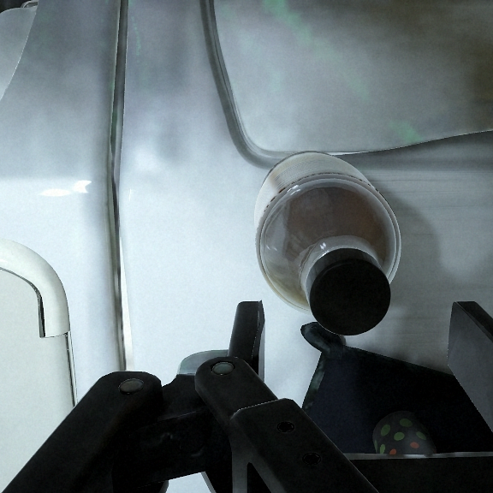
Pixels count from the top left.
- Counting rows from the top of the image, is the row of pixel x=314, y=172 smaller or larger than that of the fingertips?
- The row number is smaller for pixel x=314, y=172.
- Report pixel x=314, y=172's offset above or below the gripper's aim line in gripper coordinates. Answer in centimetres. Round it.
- The up/down offset of pixel x=314, y=172 from the tool axis, in the tool frame, is 3 cm up.
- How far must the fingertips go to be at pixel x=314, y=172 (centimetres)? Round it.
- Right now, pixel x=314, y=172 is 10 cm from the gripper tips.
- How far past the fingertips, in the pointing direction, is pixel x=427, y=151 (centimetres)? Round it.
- For the fingertips to be even with pixel x=427, y=151, the arm must advance 24 cm.
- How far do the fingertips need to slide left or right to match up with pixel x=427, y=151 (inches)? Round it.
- Lining my fingers up with pixel x=427, y=151 takes a sideways move of 3 in right.
